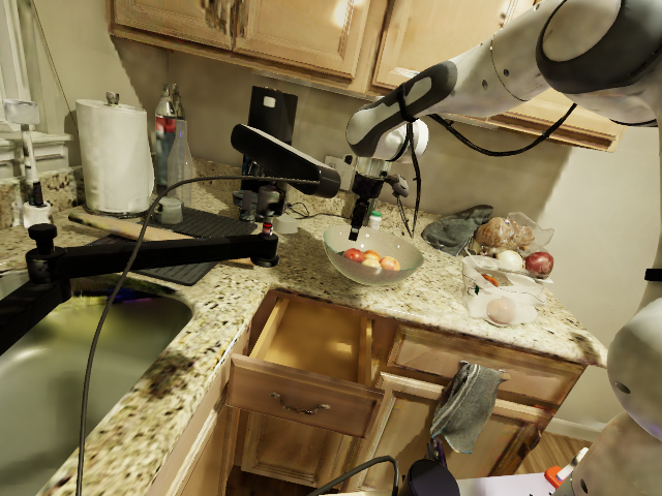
Operator: Where along the depth axis is the paper towel roll at [113, 138], counting from the camera? Roughly is fine. Tell me briefly.
Robot: Around 87 cm.
Operator: Which of the spot at pixel [224, 136] and the wooden rolling pin at [116, 224] is the camera farther from? Tell me briefly.
Robot: The spot at pixel [224, 136], by depth.
Operator: For this image, determine the depth of the spot at pixel [304, 355]. Roughly is fine. Tell me briefly.
Robot: Roughly 83 cm from the viewpoint.
